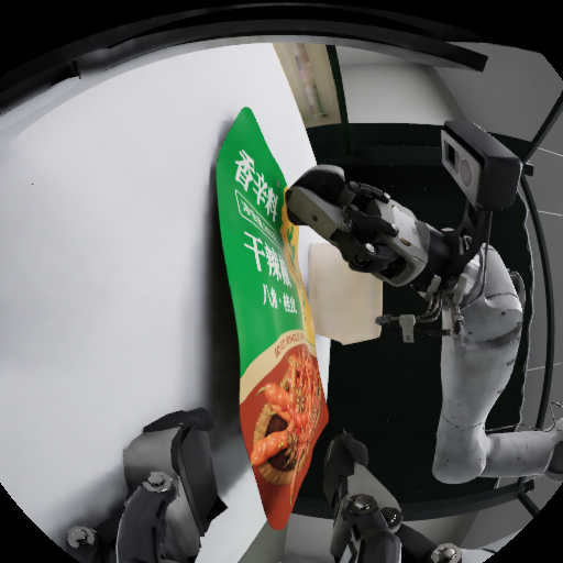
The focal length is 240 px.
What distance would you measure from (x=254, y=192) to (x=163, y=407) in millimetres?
129

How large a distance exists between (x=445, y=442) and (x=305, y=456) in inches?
11.92

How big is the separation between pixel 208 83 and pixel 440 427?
0.48 m

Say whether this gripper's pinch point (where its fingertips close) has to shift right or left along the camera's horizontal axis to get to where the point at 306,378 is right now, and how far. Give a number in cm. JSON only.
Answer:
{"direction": "right", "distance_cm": 2.1}

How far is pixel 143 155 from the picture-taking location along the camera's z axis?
6.4 centimetres

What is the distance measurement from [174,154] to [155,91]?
28 millimetres

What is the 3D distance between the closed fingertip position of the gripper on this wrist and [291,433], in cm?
1.3

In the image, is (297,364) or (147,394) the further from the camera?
(297,364)

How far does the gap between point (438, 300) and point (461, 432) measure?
250 mm

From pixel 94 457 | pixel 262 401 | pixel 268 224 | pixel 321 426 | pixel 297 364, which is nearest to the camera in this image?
pixel 94 457

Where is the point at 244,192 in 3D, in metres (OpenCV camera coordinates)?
(-0.021, -0.051, 0.130)

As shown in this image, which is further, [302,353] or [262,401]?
[302,353]

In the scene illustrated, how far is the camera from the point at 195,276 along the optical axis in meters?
0.10

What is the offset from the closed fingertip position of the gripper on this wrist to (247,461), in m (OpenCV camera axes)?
(-0.019, 0.046, 0.038)

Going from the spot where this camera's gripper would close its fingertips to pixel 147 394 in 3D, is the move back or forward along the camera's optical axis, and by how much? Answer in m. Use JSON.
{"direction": "back", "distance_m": 0.029}

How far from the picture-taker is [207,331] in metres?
0.10

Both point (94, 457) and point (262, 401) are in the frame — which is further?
point (262, 401)

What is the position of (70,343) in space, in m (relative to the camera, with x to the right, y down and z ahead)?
(-0.054, 0.016, 0.043)

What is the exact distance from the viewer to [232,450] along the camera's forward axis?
0.380 feet

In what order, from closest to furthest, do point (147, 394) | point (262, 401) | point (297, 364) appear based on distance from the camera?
point (147, 394) < point (262, 401) < point (297, 364)

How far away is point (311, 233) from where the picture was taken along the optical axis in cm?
33.7

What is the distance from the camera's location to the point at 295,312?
6.33 inches

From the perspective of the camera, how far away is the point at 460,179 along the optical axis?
11.2 cm

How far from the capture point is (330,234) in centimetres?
16.8

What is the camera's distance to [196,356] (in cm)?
9.4

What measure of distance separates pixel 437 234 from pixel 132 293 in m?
0.21

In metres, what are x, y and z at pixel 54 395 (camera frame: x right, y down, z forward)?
(-0.056, 0.028, 0.035)
